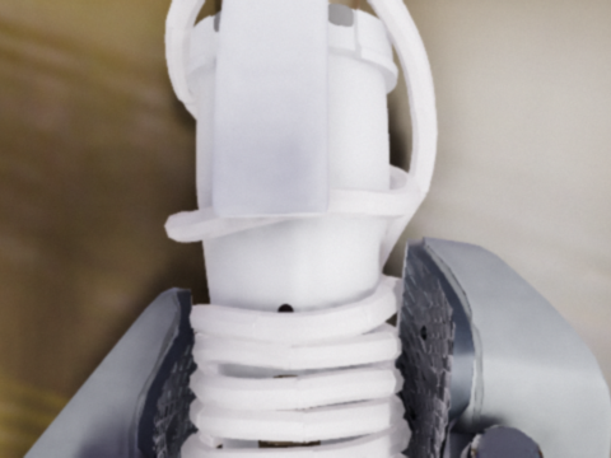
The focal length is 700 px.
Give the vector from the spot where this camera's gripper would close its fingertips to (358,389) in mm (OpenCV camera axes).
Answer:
(10, 10, -29)

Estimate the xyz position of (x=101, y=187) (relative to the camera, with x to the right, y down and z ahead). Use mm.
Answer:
(-45, -9, 153)

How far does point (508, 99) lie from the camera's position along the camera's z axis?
14.7 cm

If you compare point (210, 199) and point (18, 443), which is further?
point (18, 443)

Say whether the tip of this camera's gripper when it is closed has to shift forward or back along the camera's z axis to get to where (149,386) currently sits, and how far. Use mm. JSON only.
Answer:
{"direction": "back", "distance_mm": 30}

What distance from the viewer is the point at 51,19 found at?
15.4 centimetres

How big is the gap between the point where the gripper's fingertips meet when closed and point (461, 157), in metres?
0.048

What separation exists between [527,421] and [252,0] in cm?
6.8

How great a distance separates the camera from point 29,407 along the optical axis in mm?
155

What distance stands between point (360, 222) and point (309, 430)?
3.3cm

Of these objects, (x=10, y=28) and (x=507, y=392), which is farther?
(x=10, y=28)

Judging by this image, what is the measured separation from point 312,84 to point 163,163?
0.217 ft

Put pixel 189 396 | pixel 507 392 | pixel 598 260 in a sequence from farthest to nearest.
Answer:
1. pixel 598 260
2. pixel 189 396
3. pixel 507 392

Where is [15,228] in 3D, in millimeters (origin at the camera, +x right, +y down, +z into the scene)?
(-64, 0, 155)

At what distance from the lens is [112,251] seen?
15.3 cm

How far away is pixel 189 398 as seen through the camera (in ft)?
0.372

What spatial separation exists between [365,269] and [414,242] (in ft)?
0.043

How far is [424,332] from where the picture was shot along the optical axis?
0.102m

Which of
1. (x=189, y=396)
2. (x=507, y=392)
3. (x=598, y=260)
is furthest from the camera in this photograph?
(x=598, y=260)

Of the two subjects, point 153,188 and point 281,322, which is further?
point 153,188

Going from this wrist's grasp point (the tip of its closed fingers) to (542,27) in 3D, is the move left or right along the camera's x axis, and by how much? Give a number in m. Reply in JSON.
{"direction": "right", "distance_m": 0.052}

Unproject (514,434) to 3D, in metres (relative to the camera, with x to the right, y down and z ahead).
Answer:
(0.024, 0.023, 0.078)

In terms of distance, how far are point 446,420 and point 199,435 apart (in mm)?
46

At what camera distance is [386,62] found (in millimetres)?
115

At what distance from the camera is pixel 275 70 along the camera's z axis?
95 millimetres

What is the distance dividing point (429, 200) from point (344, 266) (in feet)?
0.149

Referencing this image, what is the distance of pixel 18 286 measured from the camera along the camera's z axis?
6.11 inches
